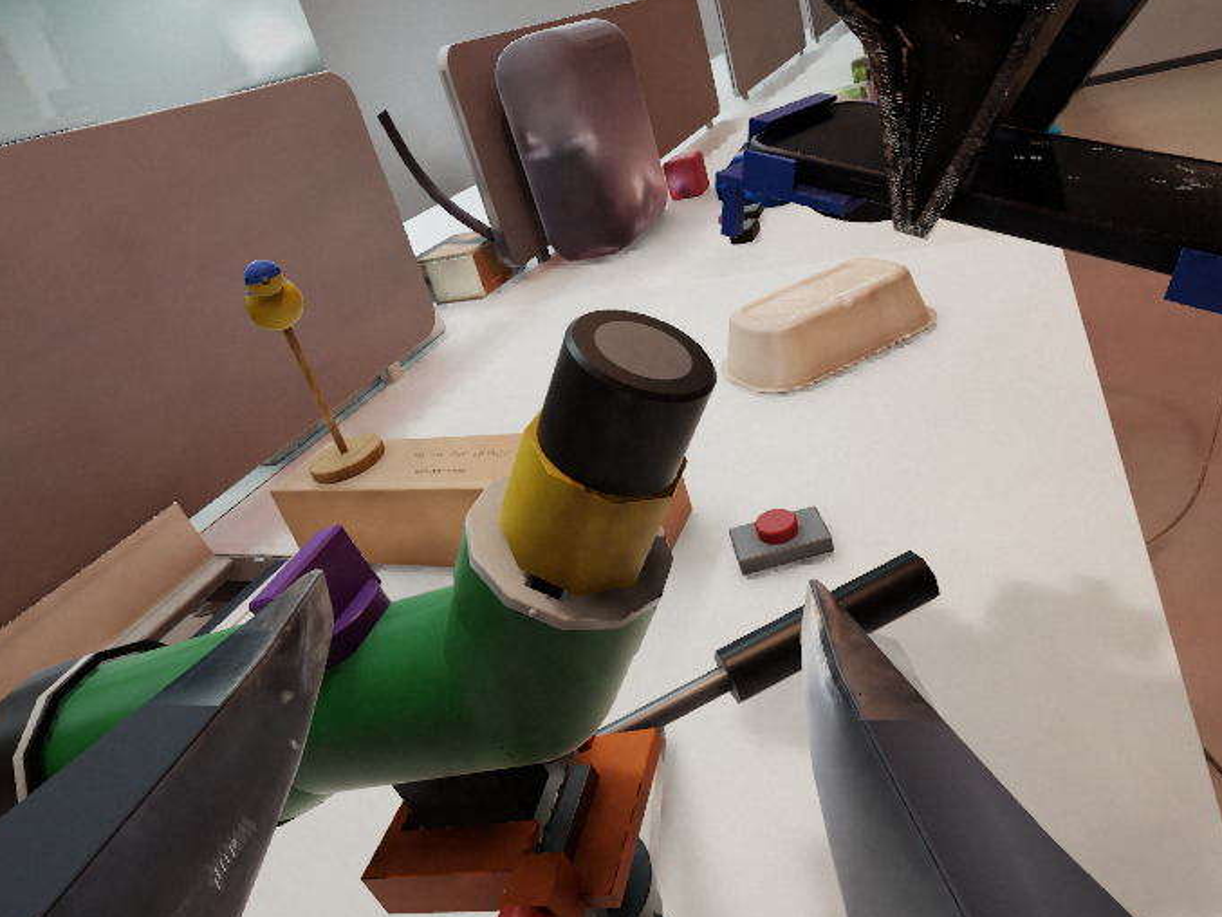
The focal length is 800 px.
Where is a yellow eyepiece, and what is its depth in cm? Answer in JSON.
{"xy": [573, 495], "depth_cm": 14.0}
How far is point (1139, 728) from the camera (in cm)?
31.0
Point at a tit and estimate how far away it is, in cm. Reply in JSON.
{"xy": [278, 302], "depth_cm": 52.6}
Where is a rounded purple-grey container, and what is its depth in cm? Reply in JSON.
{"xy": [589, 134], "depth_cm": 110.7}
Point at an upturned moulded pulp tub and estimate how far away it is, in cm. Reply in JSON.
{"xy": [795, 334], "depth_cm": 63.5}
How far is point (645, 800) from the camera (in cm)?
20.0
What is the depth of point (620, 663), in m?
0.162
